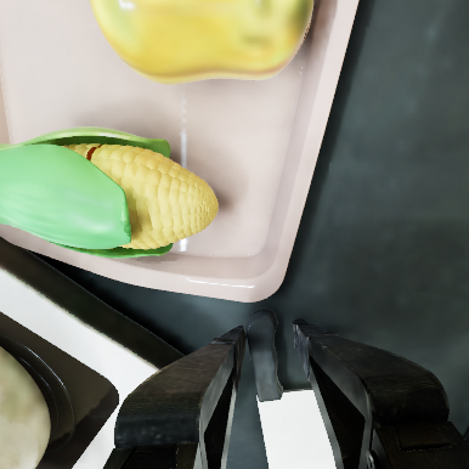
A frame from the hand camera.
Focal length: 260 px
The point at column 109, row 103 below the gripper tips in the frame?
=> No.
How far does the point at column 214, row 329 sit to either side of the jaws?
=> 3.0 cm to the left or so.
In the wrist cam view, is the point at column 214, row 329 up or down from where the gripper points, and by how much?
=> Jog 0.6 cm down.
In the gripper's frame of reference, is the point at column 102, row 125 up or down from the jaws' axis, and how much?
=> For the arm to point straight at the point at column 102, row 125, its up/down shift in the gripper frame is 9.7 cm up.
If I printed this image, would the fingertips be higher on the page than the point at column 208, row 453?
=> Yes.
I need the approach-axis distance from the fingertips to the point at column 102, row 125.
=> 1.7 cm from the fingertips.
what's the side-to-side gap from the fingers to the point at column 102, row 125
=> It's 7.1 cm to the left.
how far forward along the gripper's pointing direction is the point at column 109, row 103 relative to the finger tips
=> About 1.6 cm along the axis.
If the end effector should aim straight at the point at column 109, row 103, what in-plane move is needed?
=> 6.6 cm to the left and 10.5 cm up, roughly.
